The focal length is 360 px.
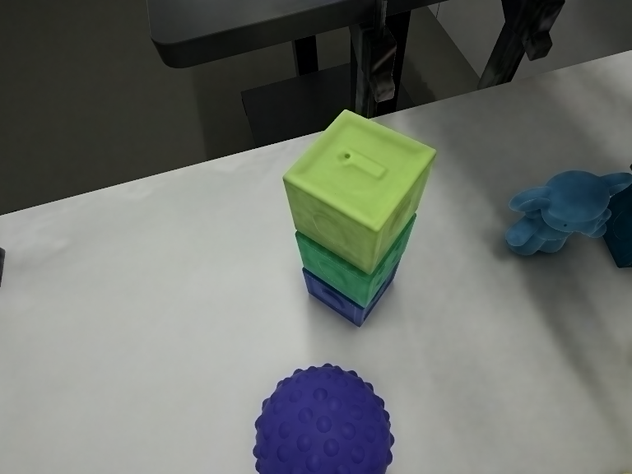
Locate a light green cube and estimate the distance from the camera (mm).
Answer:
[369, 160], 172 mm

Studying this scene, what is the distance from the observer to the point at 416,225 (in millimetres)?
333

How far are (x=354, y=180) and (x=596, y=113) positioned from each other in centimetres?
36.4

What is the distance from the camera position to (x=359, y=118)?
0.607ft

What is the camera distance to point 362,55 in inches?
14.88

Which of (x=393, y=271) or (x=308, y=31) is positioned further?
(x=308, y=31)

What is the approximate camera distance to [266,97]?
1210 mm

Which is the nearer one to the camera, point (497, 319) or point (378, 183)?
point (378, 183)

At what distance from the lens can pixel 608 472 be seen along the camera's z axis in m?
0.238

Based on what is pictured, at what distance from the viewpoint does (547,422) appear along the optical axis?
9.99 inches

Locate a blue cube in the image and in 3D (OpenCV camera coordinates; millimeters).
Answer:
(318, 285), at (2, 37, 274)

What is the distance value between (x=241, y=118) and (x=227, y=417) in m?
1.345

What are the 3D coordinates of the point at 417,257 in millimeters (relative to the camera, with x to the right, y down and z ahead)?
(90, 18, 319)

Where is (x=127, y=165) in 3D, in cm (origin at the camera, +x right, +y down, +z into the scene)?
(-72.6, -27.4, 137.7)

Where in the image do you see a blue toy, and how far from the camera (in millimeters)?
(564, 193), 244 millimeters

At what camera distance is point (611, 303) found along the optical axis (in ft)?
0.944

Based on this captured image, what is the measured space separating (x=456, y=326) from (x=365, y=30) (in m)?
0.293

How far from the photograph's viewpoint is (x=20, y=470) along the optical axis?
0.871ft

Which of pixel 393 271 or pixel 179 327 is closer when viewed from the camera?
pixel 393 271

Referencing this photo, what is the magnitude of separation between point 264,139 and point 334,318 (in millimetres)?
921
